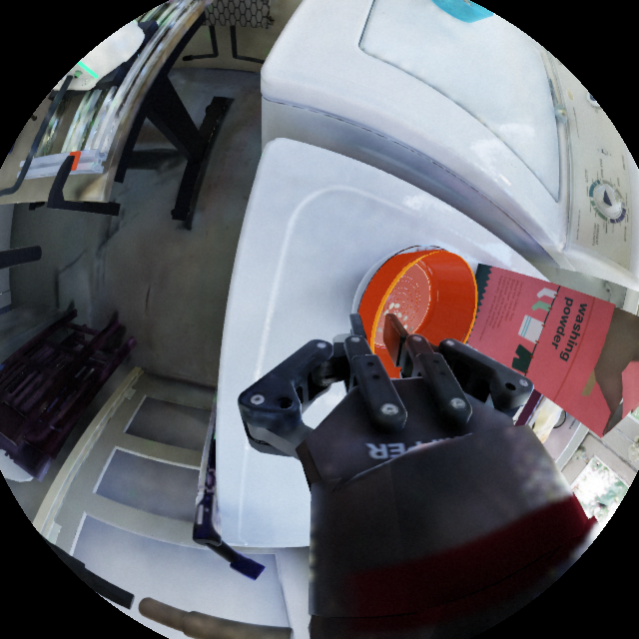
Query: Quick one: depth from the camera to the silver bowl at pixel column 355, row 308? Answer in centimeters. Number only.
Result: 17.8
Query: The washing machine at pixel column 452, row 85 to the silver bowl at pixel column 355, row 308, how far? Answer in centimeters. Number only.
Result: 31.9
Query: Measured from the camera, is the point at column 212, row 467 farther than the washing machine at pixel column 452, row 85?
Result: yes
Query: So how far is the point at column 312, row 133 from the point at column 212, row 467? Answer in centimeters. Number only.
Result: 60.6
